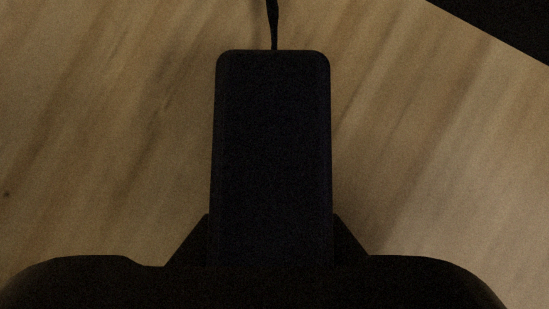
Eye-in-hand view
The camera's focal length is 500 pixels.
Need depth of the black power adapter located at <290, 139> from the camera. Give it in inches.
I'd say 4.8in.

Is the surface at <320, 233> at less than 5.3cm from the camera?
No

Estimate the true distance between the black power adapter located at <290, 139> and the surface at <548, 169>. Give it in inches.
I get 4.8in.

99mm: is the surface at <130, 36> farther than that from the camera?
Yes

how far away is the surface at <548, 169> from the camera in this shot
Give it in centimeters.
19.0cm.

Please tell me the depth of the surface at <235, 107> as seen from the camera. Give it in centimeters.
It's roughly 12.4cm from the lens.

